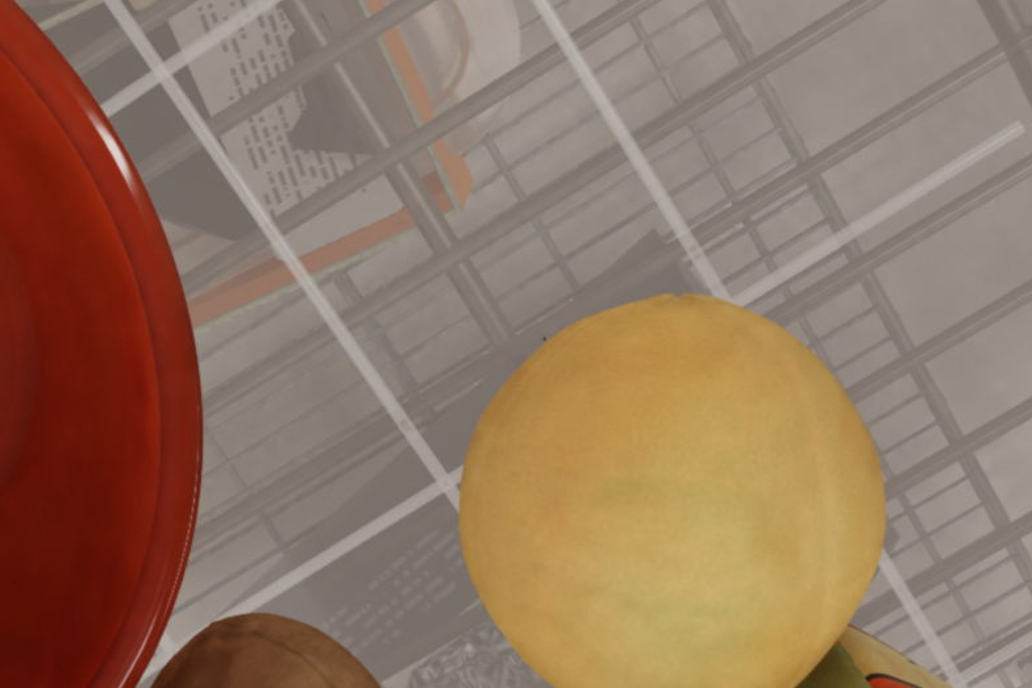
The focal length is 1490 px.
(1) Do you know how wide the yellow toy is? Reply in plain English.
Solution: My estimate is 6.2 centimetres.
